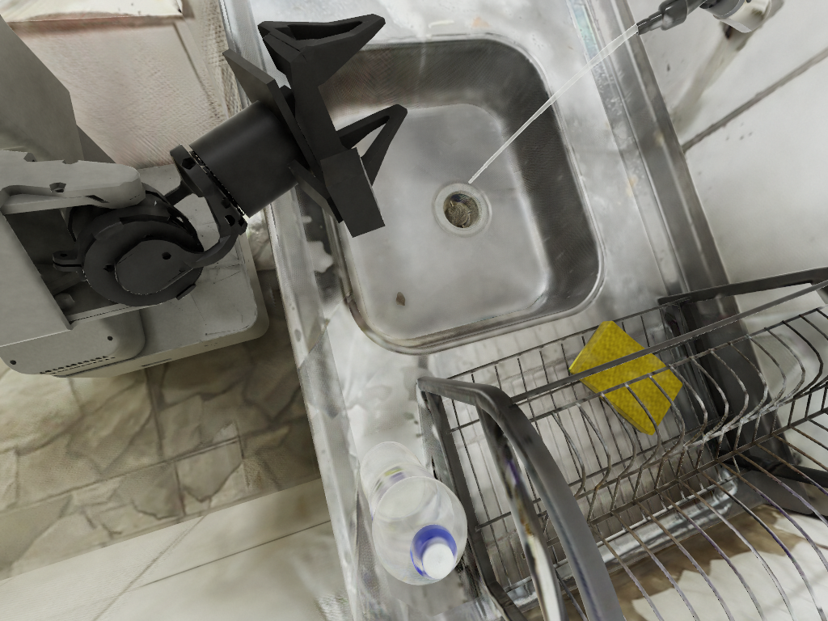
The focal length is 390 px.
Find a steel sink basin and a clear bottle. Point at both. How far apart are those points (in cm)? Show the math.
Steel sink basin: at (534, 161), depth ~ 61.8 cm
Clear bottle: at (403, 506), depth ~ 23.9 cm
Offset across the image ~ 41.1 cm
Depth offset = 61.8 - 23.9 = 37.9 cm
Total distance = sqrt(offset across the image**2 + depth offset**2) = sqrt(41.1**2 + 37.9**2) = 55.9 cm
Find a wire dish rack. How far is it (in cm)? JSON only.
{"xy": [582, 558], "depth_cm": 19.1}
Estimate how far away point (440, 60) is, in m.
0.57
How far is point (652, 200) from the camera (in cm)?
55.2
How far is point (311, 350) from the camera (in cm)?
42.5
